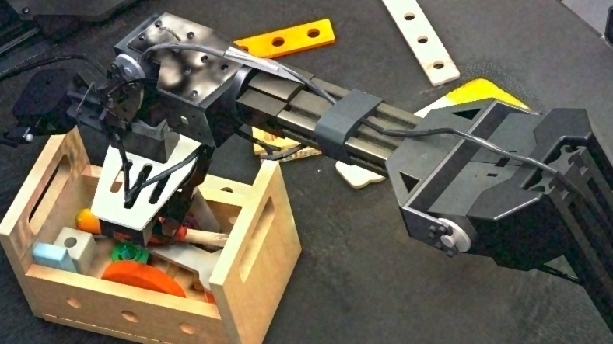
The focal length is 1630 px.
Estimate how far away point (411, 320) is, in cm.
137.3
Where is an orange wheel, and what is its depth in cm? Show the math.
Position in the image: (121, 271)
Endpoints: (106, 267), (178, 283)
Size in the image = sqrt((178 - 106)**2 + (283 - 267)**2) = 74 px
Physical size ~ 6.2 cm
Distance from the camera = focal length * physical size / size in the image = 1630 * 6.2 / 74 = 136.6 cm
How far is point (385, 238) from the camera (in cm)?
143.2
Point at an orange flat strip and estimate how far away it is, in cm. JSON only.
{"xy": [290, 39], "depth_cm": 159.3}
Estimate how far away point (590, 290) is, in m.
0.952
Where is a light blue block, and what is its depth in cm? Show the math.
Position in the image: (55, 259)
Endpoints: (32, 251), (72, 261)
Size in the image = sqrt((72 - 32)**2 + (261 - 251)**2) = 41 px
Physical size ~ 3.4 cm
Distance from the camera = focal length * physical size / size in the image = 1630 * 3.4 / 41 = 135.2 cm
